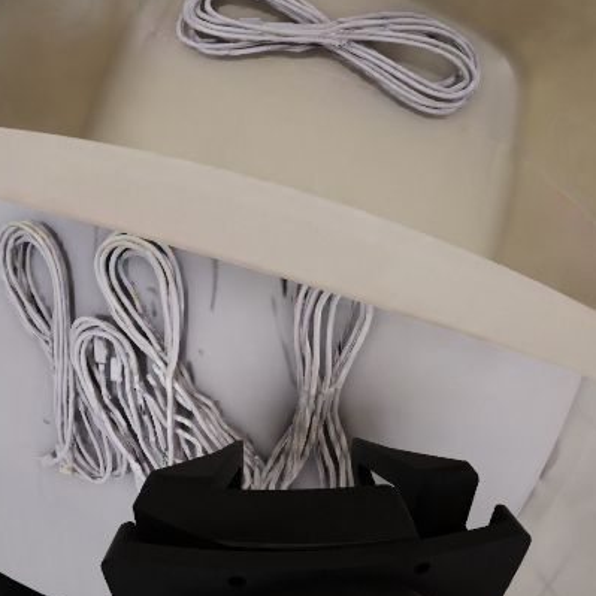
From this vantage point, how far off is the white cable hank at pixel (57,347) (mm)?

201 mm.

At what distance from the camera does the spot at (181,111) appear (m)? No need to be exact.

0.20 m.

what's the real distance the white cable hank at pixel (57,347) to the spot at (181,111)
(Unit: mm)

166 mm.

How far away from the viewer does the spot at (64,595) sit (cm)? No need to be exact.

25 cm.

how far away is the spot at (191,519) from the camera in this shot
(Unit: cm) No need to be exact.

8 cm.

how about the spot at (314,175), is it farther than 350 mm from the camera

No.

